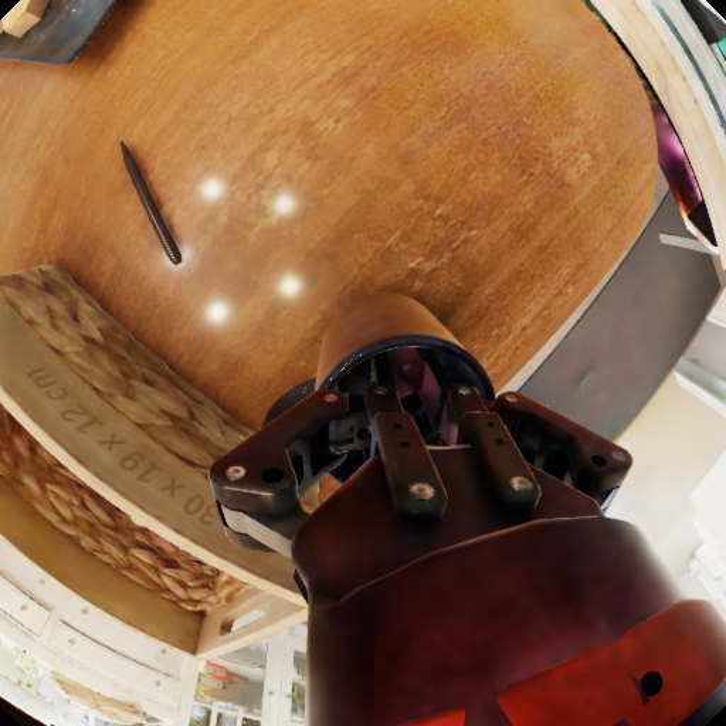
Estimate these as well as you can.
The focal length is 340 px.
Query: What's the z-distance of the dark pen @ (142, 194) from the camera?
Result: Looks like 170 mm.
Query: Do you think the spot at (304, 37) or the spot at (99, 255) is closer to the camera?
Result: The spot at (304, 37), by the look of it.
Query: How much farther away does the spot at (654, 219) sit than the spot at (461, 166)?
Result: Estimated 735 mm.
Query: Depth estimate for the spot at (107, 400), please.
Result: The spot at (107, 400) sits about 155 mm away.
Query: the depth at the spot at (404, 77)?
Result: 163 mm, roughly.
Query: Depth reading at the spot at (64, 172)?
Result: It's about 159 mm away.
